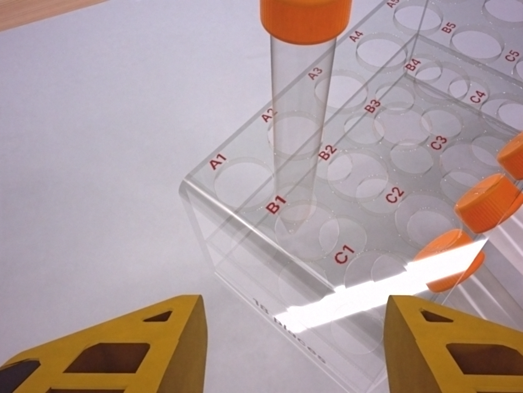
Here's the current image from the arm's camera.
[request] State the lateral offset of the spot at pixel x=514, y=274 with respect to the gripper tips. In cm, please. Use signs: + is right.
[reply] 9.6
[request] quick check: the spot at pixel x=63, y=1 left or right of the tool tip
[reply] left
[request] The spot at pixel x=194, y=148 is how far from the camera? In cm, please.
[reply] 23.0
[request] The spot at pixel x=514, y=274 — depth? In cm, please.
[reply] 18.6
[request] What advance is still needed to bring the fingertips level with the spot at pixel x=63, y=1? In cm, please.
[reply] 28.7
